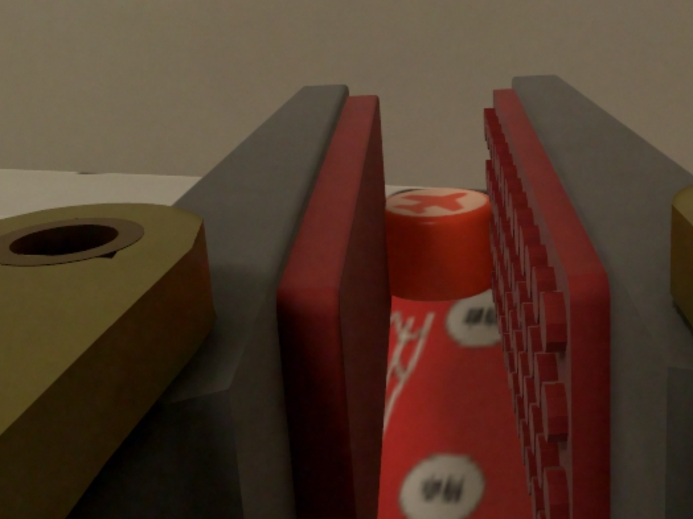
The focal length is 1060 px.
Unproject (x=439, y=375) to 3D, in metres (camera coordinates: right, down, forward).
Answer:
(0.012, 0.015, 0.139)

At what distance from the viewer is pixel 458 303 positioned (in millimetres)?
148

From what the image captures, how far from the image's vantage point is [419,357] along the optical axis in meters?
0.142

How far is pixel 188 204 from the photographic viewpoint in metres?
0.065

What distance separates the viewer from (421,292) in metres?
0.103

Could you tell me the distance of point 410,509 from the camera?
12.7 cm

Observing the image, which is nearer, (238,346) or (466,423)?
(238,346)

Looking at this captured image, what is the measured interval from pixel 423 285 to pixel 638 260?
0.054 metres

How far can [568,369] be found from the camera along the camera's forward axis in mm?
53

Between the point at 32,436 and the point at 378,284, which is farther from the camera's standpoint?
the point at 378,284

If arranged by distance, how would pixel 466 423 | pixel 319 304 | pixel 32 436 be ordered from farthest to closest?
pixel 466 423
pixel 319 304
pixel 32 436

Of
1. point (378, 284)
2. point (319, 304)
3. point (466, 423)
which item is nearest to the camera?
point (319, 304)

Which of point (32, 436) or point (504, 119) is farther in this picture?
point (504, 119)

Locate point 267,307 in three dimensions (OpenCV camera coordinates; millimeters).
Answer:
(-4, 2, 49)

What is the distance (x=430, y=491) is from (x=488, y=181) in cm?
4.5

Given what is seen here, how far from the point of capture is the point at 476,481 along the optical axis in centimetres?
12.6

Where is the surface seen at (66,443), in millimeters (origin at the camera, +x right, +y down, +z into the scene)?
(-8, 5, 31)

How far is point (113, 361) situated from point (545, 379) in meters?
0.030

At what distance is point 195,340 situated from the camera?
4.1cm

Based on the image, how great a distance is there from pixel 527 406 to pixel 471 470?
6.3 cm

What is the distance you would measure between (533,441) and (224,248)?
22mm

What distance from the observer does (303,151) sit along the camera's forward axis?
7.7 cm
